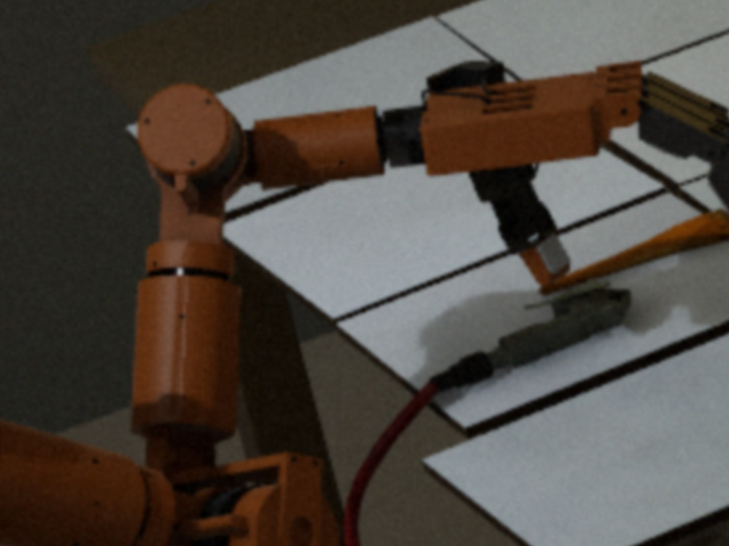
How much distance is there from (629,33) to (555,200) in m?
0.328

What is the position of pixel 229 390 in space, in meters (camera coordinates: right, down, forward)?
(-0.095, 0.083, 3.832)

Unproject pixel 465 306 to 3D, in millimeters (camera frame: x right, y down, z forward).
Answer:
(77, 25, 4198)

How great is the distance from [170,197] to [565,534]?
14.56 inches

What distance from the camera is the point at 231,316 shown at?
12.607 ft

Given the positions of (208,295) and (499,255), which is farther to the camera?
(499,255)

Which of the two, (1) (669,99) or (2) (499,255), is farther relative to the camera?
(2) (499,255)

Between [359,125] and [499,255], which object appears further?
[499,255]

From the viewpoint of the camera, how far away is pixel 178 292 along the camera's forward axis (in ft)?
12.560

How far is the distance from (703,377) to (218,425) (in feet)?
1.263

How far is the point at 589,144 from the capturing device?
384.2 cm

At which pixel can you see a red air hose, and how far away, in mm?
(414, 406), 4048 mm

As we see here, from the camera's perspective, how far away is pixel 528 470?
12.830 feet

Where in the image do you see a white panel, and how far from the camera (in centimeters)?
[706,417], 391.9 centimeters

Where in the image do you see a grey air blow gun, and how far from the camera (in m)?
[531, 343], 4.067 m

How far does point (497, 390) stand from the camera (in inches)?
159.32

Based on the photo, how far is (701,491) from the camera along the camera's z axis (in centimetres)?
381.2

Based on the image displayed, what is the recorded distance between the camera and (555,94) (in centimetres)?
389.3

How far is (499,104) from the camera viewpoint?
3886 millimetres

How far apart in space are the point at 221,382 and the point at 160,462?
0.230 feet
